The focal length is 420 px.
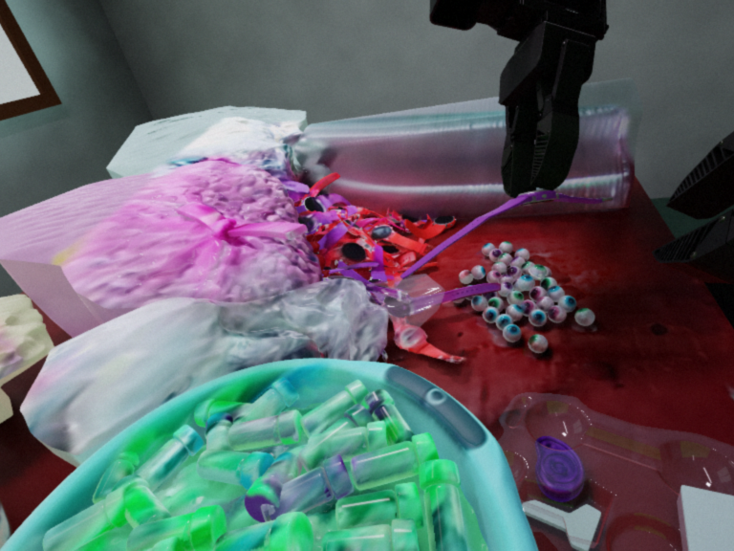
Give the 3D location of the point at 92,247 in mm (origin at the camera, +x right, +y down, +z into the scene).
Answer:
(-283, -29, 430)

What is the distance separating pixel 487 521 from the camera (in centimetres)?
21.6

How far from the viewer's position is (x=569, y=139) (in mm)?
370

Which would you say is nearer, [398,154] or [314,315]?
[314,315]

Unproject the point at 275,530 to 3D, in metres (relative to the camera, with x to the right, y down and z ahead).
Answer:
(-0.042, 0.118, 0.194)

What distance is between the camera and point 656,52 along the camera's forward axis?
1791mm

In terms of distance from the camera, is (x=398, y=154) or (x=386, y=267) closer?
(x=386, y=267)

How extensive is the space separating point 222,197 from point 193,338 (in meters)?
0.23

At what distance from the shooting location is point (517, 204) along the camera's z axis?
1.234 ft

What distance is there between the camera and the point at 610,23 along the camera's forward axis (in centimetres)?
177.8

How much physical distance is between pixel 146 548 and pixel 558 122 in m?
0.42

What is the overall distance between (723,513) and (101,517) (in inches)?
14.82

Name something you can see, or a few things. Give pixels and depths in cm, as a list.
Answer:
- red watch (384, 233): 63.8 cm
- purple toy watch (525, 199): 38.0 cm
- small cylindrical container (175, 451): 29.3 cm

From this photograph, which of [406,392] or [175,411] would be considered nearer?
[406,392]

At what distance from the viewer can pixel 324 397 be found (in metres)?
0.33

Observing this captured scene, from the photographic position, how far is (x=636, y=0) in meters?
1.72

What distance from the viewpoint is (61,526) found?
25.1 centimetres

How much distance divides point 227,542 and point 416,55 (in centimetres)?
220.5
